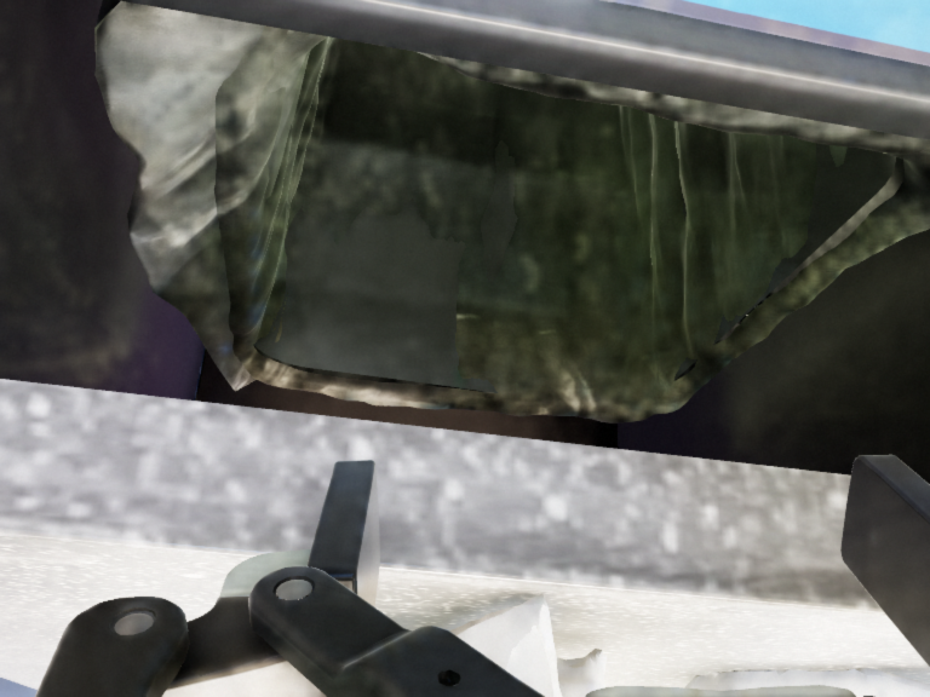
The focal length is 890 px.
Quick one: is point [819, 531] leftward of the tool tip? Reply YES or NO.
NO
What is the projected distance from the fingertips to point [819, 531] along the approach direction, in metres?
0.031 metres
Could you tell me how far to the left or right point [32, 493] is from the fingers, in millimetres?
left 116 millimetres
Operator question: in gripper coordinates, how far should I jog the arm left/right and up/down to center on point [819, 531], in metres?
right 0.060 metres; down 0.032 metres
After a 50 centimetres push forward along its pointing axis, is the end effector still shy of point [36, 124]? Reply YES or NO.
NO
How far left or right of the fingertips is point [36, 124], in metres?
left 0.186 metres
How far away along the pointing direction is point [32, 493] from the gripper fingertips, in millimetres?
13 millimetres
